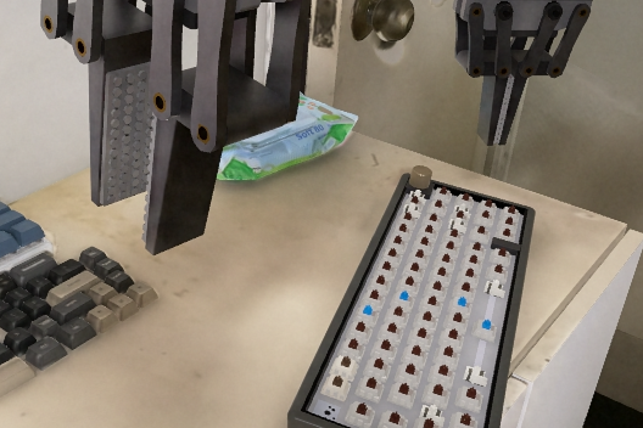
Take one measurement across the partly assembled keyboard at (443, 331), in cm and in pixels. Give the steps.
True size ≈ 11.5 cm
Edges: (342, 299), (512, 354)
Size in pixels = √((512 - 342)² + (354 - 299)²) = 179 px
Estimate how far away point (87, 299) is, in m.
0.588
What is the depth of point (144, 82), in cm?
28.1
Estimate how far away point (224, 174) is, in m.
0.746
